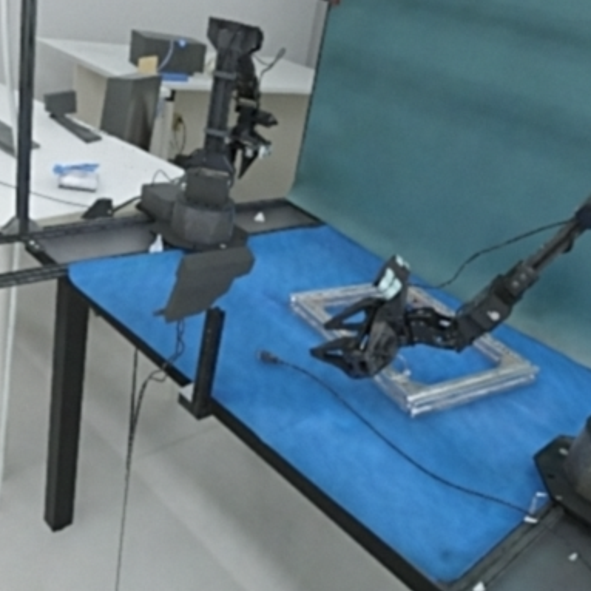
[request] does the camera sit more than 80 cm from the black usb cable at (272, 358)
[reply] Yes.
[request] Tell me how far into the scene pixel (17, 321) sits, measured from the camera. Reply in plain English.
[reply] The estimated depth of pixel (17, 321) from the camera is 245 cm.
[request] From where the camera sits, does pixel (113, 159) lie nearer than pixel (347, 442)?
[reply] No.
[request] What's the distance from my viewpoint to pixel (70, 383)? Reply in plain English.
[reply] The camera sees pixel (70, 383) at a depth of 149 cm.
